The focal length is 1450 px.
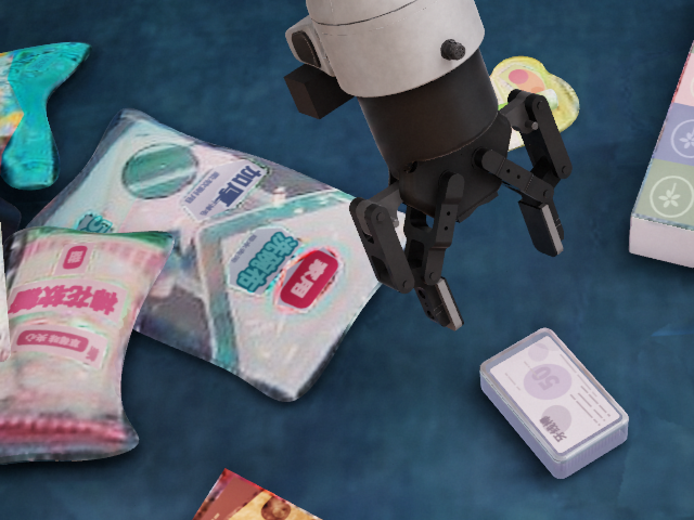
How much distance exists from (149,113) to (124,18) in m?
0.120

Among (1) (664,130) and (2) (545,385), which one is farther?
(1) (664,130)

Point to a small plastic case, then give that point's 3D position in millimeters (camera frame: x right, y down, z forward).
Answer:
(560, 381), at (138, 79, 937)

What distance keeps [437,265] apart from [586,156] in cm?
27.4

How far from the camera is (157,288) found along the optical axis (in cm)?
103.8

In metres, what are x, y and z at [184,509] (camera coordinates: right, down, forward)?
(-0.105, 0.162, 0.937)

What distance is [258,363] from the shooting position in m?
0.992

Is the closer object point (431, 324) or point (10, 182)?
point (431, 324)

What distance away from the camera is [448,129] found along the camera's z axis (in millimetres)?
806

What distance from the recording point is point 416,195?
2.745ft

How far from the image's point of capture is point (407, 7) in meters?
0.763

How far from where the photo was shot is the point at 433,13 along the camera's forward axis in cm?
77.0

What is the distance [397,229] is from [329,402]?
0.146 metres

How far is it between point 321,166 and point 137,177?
14.1 centimetres

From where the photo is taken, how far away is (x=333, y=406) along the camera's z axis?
974 millimetres

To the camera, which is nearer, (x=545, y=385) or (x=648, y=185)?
(x=545, y=385)

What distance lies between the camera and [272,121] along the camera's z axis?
3.758ft

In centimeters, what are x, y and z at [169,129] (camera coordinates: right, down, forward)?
(-13.9, -10.3, 113.7)
